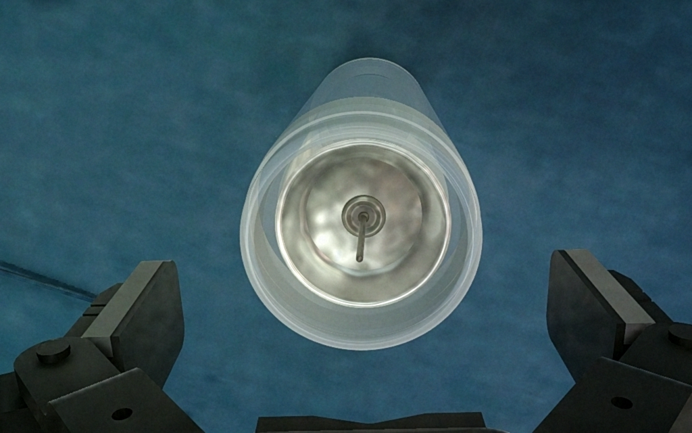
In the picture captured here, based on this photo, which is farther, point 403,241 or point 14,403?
point 403,241

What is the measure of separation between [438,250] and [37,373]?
0.345ft

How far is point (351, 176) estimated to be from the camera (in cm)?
17.8

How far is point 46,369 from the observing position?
0.326 ft

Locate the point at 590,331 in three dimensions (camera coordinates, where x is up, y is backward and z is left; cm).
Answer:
(-2.2, -12.1, -4.6)

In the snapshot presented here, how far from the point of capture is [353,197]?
0.588ft

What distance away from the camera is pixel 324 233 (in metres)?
0.183

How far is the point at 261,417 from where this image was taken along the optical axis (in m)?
0.089

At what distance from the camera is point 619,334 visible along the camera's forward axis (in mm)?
110

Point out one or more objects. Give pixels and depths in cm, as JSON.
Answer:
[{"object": "small silver bowl", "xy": [380, 194], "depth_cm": 17.9}]

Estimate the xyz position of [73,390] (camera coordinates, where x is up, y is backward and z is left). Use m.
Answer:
(-0.025, -0.094, 0.040)

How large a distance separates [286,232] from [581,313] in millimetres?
81

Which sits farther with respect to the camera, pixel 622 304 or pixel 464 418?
pixel 622 304

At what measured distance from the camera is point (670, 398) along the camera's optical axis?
7.9 cm

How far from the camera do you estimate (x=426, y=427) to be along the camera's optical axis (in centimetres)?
8.6

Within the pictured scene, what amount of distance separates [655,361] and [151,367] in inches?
3.57

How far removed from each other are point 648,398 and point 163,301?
0.095 meters

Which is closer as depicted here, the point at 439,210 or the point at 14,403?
the point at 14,403
